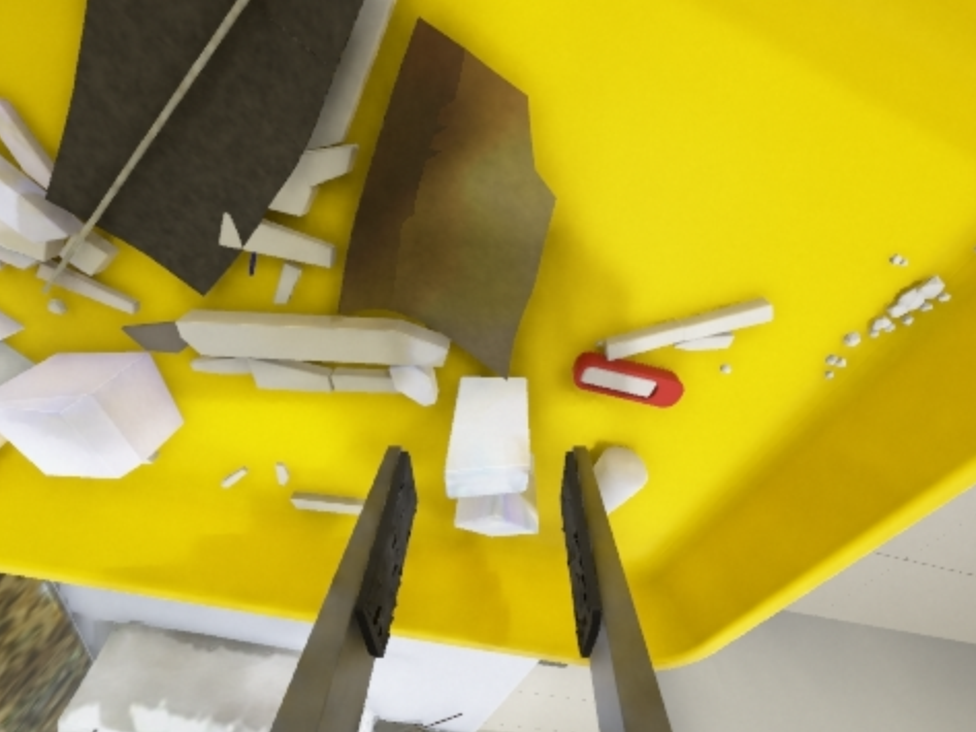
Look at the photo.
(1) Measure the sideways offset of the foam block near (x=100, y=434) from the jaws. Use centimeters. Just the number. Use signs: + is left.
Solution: 12.0
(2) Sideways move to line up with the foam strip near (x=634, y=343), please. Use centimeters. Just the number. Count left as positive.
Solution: -4.7
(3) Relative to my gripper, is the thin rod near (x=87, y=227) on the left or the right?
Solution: left
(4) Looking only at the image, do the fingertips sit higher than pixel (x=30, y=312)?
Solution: no
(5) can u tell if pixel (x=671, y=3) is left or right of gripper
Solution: right
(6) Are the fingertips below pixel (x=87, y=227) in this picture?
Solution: yes
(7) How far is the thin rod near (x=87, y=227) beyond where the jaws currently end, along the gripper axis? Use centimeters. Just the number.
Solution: 2.4
